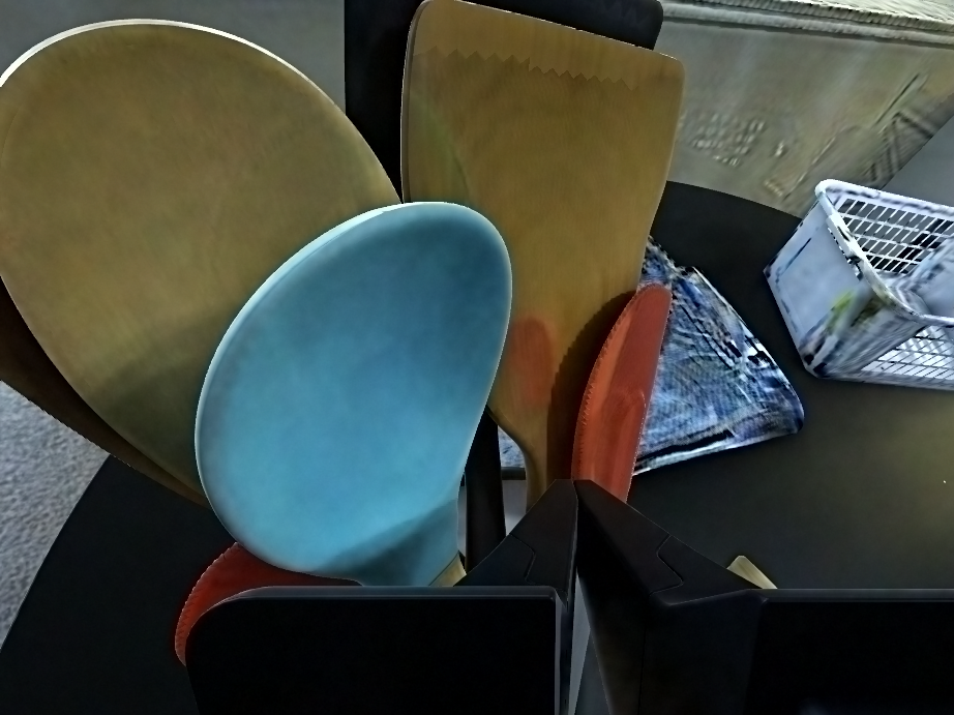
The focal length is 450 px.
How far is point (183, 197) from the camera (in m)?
0.068
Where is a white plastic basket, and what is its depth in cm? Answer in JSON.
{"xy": [872, 345], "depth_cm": 42.3}
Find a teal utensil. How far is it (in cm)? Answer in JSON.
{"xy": [374, 324], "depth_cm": 7.3}
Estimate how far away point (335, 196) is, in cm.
7.8
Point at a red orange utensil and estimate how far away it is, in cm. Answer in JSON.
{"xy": [618, 398], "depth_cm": 13.6}
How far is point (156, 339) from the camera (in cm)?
7.5
